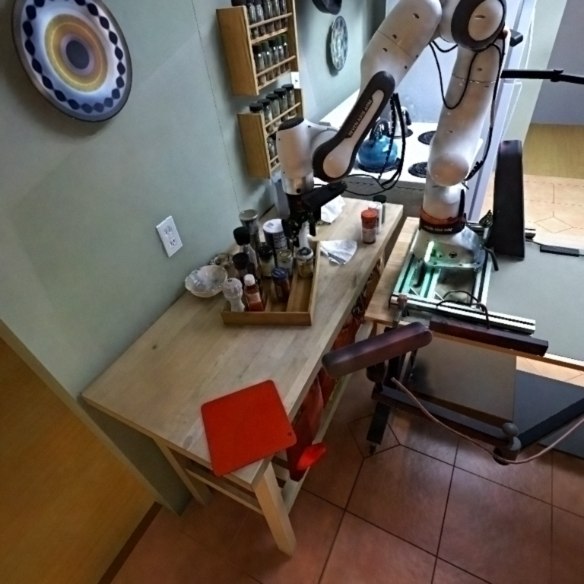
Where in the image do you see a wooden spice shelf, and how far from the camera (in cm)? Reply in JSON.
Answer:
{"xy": [236, 33], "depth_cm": 109.3}

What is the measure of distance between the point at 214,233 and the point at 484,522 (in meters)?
1.51

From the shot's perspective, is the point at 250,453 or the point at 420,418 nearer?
the point at 250,453

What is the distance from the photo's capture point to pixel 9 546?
5.056ft

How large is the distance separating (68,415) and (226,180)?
5.302 feet

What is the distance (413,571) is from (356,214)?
1354 millimetres

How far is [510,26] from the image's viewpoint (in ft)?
5.86

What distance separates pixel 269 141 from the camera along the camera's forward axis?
1.36 metres

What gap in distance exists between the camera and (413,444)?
1.68 metres

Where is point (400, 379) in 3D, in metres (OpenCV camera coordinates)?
(0.576, 0.463, 1.941)

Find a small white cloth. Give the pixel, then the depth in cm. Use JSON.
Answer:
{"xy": [340, 250], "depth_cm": 130.5}

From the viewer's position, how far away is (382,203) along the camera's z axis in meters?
1.34

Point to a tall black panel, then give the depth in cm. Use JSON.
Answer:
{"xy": [505, 213], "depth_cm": 116.2}

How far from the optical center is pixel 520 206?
1.13 metres

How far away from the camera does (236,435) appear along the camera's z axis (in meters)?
0.82

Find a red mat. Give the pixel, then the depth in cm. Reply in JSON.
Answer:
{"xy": [262, 421], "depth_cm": 84.0}

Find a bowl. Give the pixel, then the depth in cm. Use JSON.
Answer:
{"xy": [204, 277], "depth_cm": 124.6}

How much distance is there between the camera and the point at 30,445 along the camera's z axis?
6.192 feet

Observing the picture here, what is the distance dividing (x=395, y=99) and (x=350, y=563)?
1.56 meters

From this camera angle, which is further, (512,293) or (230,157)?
(230,157)

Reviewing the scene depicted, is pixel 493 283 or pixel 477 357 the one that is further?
pixel 477 357

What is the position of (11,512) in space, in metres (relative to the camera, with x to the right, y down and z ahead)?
(-1.260, 0.993, 1.643)
